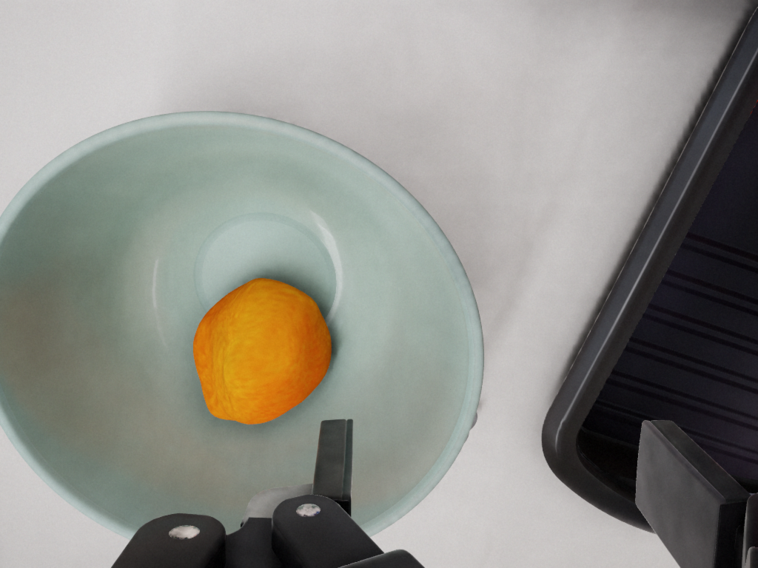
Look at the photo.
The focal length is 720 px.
Input: I need the distance from the fingertips to the orange fruit. [m] Round it.
Output: 0.13 m.
Input: Please say distance from gripper finger tip until point (645, 257). [m] Round it.
Output: 0.14 m.
Input: Compute the x-y correction (end-effector frame, no approach) needed to point the gripper at point (8, 482). [m] Round it.
Output: 0.21 m left, 0.11 m down.
Input: Give the lateral move that would center the gripper on point (1, 347). [m] Round it.
Output: 0.15 m left.
